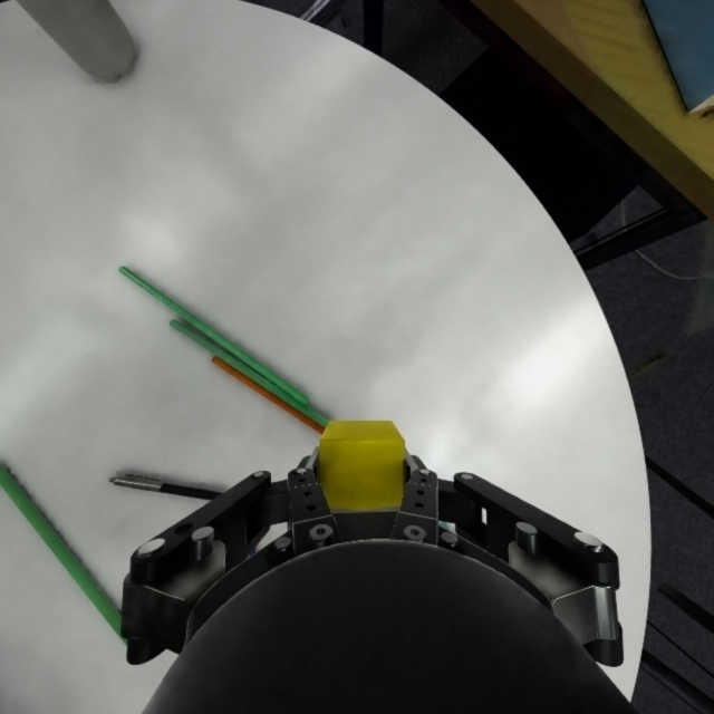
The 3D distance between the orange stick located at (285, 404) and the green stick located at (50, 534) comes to 0.287 m.
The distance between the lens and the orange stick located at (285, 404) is 0.246 m.
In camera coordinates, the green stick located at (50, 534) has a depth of 0.252 m.
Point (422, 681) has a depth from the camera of 0.020 m.
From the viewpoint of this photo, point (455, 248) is 0.253 m away.
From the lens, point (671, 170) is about 0.261 m away.
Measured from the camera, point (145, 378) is 0.260 m away.
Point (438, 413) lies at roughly 0.248 m from the camera.
